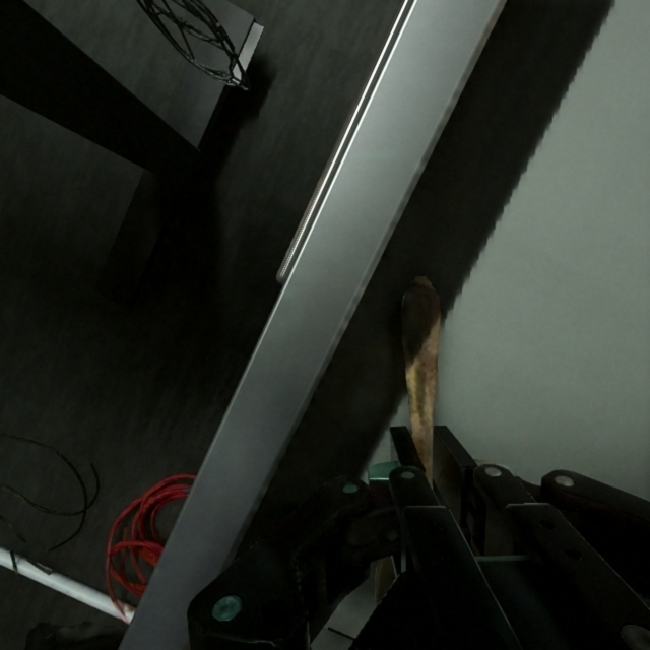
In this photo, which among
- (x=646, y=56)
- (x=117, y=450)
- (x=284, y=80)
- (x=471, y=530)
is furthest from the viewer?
(x=117, y=450)

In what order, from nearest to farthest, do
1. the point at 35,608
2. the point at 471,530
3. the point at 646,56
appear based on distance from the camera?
the point at 471,530
the point at 646,56
the point at 35,608

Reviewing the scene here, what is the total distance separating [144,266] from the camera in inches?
30.84

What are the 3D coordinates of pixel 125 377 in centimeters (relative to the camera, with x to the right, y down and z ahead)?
(-47.4, 12.4, 91.1)

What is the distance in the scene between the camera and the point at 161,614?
10.2 centimetres

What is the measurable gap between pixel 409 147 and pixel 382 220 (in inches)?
0.64

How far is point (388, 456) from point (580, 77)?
171mm

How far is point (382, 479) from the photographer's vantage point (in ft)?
0.412

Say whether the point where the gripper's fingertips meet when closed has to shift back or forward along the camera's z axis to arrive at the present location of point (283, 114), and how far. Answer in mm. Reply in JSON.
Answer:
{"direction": "forward", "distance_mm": 649}

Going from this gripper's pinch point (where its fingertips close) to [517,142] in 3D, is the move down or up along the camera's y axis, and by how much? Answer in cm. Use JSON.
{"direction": "up", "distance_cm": 12.4}

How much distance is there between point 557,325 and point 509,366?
26 mm

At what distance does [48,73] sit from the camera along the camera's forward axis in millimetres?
376

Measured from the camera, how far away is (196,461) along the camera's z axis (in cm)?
93.7

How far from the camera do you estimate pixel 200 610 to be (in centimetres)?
7.3

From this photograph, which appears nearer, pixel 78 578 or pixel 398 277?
pixel 398 277

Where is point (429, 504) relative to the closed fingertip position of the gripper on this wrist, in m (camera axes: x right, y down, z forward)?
(-0.012, -0.004, -0.060)

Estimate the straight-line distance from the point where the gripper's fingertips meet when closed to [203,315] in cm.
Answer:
79.0

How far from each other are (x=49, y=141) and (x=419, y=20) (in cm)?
103.8

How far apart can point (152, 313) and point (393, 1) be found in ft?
2.724

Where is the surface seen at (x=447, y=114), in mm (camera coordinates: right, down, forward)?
(26, -45, 81)

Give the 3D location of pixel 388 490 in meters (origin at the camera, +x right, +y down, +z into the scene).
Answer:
(0.020, 0.051, 0.120)

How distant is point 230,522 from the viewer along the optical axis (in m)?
0.097

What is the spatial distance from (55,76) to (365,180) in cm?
46.5

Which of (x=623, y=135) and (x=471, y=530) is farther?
(x=623, y=135)

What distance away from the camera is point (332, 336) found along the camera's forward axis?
0.089 meters

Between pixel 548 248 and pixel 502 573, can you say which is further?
pixel 548 248

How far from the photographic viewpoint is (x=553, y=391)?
16.6cm
